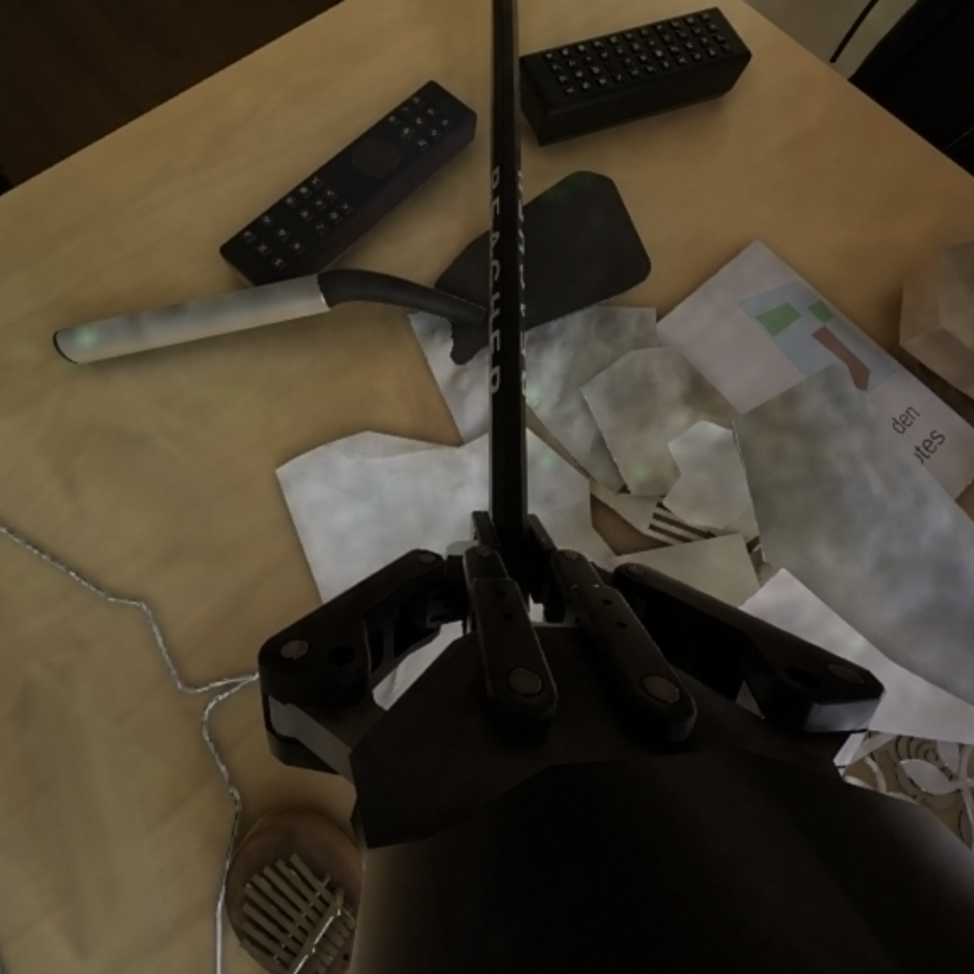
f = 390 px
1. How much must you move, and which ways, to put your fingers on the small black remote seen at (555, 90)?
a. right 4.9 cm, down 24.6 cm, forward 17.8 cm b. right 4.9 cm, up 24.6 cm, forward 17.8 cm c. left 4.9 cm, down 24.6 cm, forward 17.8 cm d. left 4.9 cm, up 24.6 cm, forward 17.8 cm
b. right 4.9 cm, up 24.6 cm, forward 17.8 cm
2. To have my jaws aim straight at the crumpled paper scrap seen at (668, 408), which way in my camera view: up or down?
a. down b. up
b. up
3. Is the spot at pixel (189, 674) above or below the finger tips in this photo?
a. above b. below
b. below
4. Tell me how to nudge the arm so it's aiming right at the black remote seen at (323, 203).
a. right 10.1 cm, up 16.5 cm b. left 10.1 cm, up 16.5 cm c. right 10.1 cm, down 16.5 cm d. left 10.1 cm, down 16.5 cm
b. left 10.1 cm, up 16.5 cm
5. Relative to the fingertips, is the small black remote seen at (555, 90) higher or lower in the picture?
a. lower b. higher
b. higher
